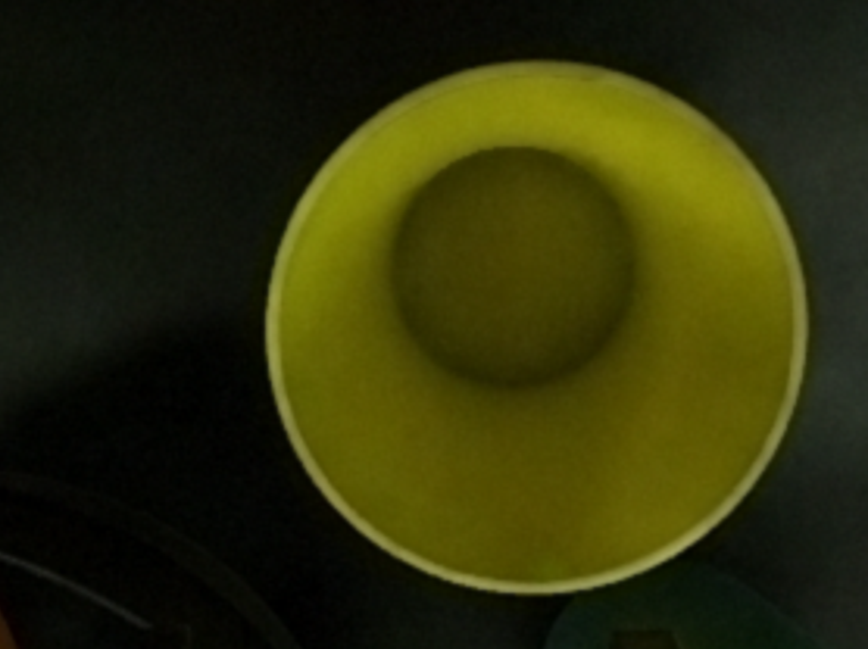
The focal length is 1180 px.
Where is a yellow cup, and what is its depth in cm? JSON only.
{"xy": [529, 344], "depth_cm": 25.3}
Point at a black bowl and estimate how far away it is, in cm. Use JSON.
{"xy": [138, 538], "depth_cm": 20.5}
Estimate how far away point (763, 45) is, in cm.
24.0
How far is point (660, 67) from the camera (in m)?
0.24
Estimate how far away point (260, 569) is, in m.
0.27
